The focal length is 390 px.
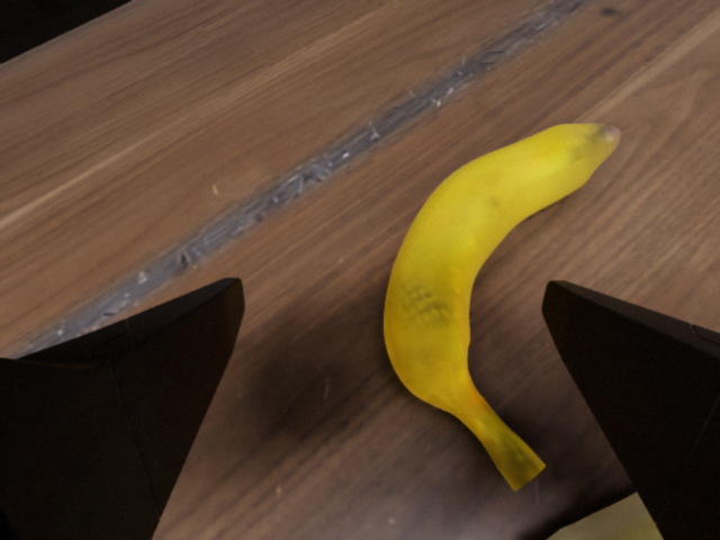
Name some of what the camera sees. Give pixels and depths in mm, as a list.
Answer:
- yellow banana (452, 210): 161 mm

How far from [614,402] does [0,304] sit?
0.275 meters

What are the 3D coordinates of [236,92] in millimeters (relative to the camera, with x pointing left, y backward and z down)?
(84, -264, -121)

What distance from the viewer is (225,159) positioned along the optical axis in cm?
23.7

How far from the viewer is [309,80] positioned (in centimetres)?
26.2

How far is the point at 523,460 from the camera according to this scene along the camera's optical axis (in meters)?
0.133

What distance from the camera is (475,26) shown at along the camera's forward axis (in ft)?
0.885

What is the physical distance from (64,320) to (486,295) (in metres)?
0.210

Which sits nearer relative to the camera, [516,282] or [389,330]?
[389,330]

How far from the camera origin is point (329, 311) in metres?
0.185

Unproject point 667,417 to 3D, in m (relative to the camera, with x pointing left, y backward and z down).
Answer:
(-0.056, -0.071, 0.027)

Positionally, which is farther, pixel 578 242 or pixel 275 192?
pixel 275 192

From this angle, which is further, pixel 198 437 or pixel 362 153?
pixel 362 153

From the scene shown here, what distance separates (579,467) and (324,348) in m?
0.110

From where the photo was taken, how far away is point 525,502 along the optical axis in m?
0.143

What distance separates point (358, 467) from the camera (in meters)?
0.153

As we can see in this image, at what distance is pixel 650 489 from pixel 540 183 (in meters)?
0.129

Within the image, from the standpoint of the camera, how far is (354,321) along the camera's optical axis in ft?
0.594
